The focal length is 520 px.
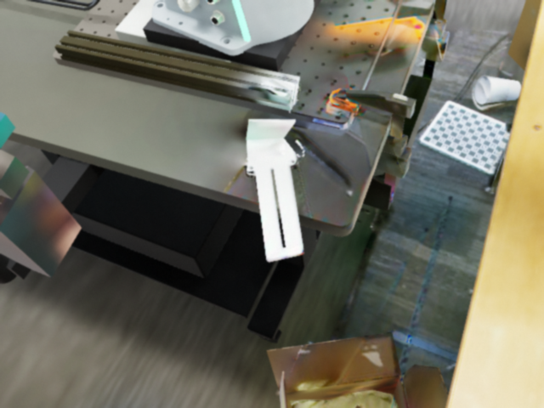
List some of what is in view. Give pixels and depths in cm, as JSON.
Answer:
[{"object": "white bracket", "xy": [272, 155], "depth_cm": 62.8}]

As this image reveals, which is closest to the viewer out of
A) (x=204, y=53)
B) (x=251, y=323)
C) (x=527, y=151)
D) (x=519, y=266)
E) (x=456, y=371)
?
(x=456, y=371)

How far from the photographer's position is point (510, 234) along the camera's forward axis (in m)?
0.495

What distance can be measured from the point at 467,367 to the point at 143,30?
0.599 meters

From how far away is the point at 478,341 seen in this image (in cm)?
44.5

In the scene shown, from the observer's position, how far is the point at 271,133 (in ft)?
2.083

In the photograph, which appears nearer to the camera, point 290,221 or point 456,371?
point 456,371

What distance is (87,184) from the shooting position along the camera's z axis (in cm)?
70.3

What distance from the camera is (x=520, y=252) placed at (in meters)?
0.485

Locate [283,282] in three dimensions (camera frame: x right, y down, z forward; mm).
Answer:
(29, 200, 1317)

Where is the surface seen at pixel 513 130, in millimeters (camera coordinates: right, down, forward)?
(262, -80, 561)

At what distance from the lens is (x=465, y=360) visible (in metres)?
0.438

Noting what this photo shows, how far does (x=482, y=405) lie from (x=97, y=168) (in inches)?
21.47

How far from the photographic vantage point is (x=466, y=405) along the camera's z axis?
0.419m

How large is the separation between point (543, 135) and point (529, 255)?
0.487ft

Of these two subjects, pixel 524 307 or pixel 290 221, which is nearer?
pixel 524 307

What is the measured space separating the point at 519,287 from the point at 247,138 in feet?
1.137

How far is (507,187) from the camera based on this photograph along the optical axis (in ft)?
1.717
